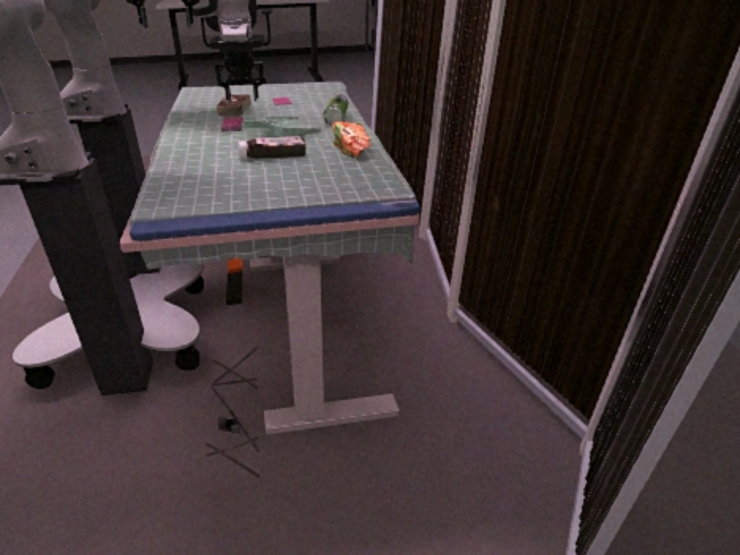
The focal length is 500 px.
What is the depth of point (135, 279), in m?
1.87
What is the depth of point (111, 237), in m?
1.36
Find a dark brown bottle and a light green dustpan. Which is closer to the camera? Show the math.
Dark brown bottle: at (298, 146), depth ≈ 122.8 cm
Light green dustpan: at (277, 122), depth ≈ 147.5 cm
Comparison: 122.8 < 147.5
Answer: dark brown bottle
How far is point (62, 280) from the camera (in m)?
1.32
